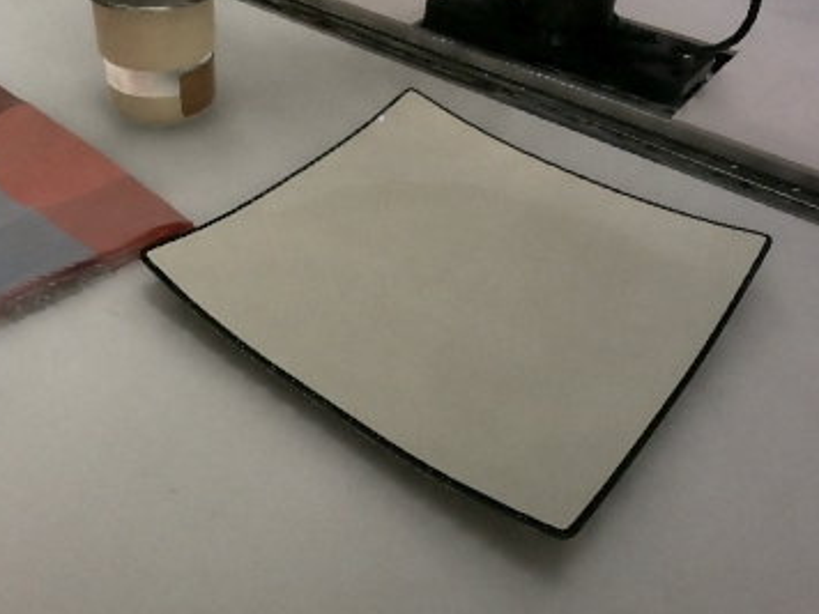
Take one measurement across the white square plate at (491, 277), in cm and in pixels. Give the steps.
Real size ≈ 21.7 cm
Edge pixels: (293, 172), (675, 401)
Size in pixels = √((675 - 293)² + (401 - 172)²) = 445 px
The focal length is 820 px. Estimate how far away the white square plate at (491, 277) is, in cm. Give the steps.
Distance from the camera = focal length × real size / size in pixels = 820 × 21.7 / 445 = 40.0 cm
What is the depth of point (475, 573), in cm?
27.9
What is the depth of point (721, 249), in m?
0.392
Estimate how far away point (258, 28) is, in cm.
62.6
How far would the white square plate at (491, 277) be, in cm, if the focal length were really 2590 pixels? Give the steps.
Distance from the camera = focal length × real size / size in pixels = 2590 × 21.7 / 445 = 126.3 cm
